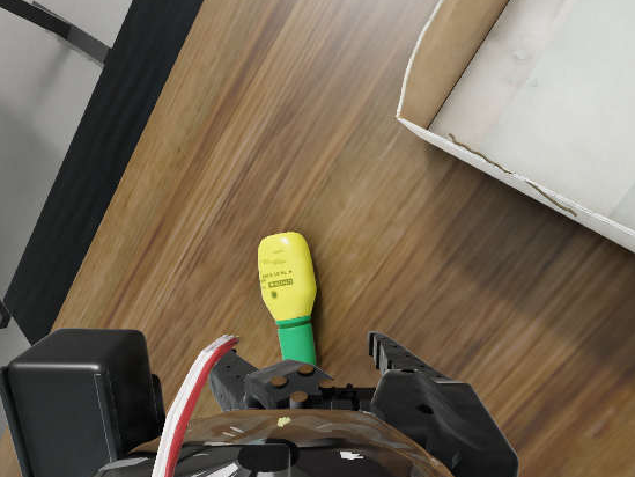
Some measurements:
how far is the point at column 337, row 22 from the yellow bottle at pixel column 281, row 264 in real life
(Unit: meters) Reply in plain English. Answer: Between the yellow bottle at pixel column 281, row 264 and the point at column 337, row 22, the distance is 0.173 m.
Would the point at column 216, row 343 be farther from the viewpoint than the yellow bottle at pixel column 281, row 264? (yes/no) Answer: No.
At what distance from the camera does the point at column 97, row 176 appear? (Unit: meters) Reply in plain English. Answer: In this image, the depth of the point at column 97, row 176 is roughly 0.863 m.
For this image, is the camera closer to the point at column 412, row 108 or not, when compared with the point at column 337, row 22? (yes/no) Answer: Yes.
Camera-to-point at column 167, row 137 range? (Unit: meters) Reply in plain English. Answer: In camera coordinates, the point at column 167, row 137 has a depth of 0.344 m.
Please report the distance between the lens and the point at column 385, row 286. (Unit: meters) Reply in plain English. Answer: The distance between the camera and the point at column 385, row 286 comes out to 0.249 m.
